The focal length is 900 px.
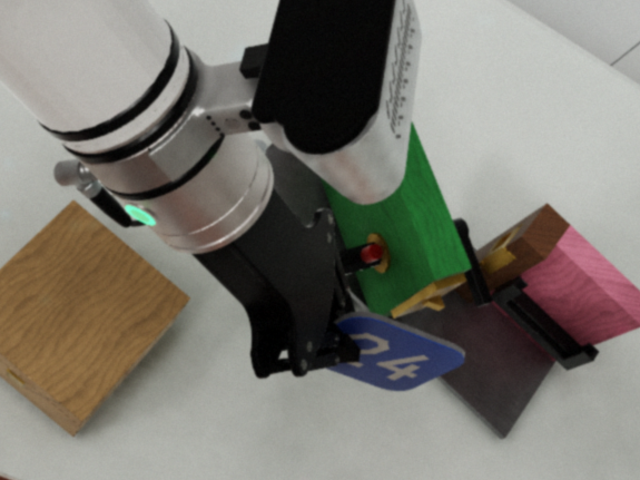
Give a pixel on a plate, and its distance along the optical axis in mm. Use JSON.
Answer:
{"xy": [386, 349], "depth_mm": 488}

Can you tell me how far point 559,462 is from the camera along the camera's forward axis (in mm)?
726

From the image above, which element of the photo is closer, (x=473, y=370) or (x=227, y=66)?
(x=227, y=66)

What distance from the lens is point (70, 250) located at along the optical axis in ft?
1.924

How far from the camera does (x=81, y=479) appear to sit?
0.616 meters

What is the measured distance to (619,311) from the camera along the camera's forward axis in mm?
639

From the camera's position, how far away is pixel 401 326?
1.529ft

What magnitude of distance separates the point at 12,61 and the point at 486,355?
1.706 feet

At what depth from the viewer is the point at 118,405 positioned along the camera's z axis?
0.637 meters

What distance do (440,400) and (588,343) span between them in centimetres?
12.4

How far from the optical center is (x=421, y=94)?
801mm

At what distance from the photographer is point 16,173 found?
66.6cm

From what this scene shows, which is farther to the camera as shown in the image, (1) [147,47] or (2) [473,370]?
(2) [473,370]

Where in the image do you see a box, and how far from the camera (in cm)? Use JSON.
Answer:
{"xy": [79, 321], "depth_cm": 57.4}

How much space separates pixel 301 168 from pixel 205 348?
0.162 meters

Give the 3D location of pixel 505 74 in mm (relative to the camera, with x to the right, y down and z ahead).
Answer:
(178, -159, 839)

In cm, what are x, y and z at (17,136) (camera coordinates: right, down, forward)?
(-22.3, -7.8, 67.4)

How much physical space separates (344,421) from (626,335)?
0.275 metres
